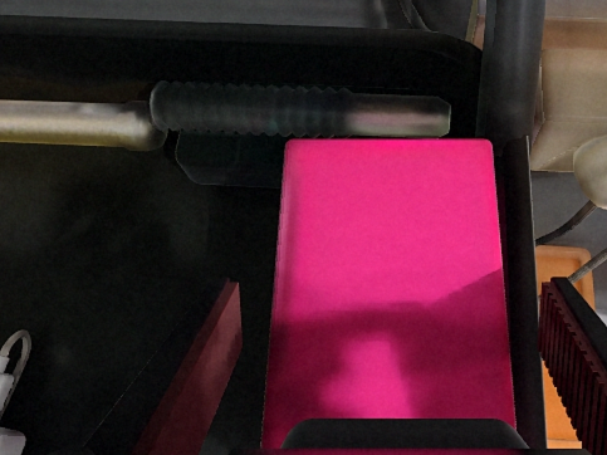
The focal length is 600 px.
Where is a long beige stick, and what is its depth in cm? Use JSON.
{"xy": [103, 131], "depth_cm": 25.8}
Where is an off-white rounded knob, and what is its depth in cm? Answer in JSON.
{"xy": [606, 158], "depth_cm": 27.3}
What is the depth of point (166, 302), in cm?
25.9
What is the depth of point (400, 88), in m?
0.274
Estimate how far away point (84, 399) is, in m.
0.243
